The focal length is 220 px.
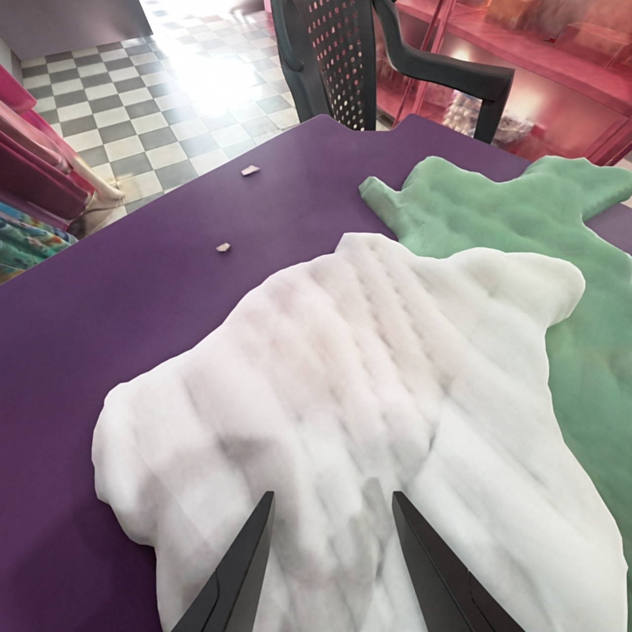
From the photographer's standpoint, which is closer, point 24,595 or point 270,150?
point 24,595

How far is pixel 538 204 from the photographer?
227 mm

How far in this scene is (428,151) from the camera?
0.973 feet

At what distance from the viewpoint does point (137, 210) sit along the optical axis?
24.9cm

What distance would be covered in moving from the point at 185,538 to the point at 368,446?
9.9 centimetres

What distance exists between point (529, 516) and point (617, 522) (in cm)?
8.3

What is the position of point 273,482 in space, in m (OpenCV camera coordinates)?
(-0.023, 0.091, 0.119)

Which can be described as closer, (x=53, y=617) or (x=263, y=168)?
(x=53, y=617)

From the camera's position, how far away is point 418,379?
141 mm

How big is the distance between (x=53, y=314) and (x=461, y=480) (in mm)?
329

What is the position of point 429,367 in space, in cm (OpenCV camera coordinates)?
(7.5, 3.4, 14.4)

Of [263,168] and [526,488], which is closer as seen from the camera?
[526,488]

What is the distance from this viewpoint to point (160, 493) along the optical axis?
11.5cm

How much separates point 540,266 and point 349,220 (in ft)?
0.551

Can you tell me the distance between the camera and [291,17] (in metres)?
0.381

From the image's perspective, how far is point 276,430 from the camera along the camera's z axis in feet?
0.441

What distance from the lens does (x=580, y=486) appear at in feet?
0.324
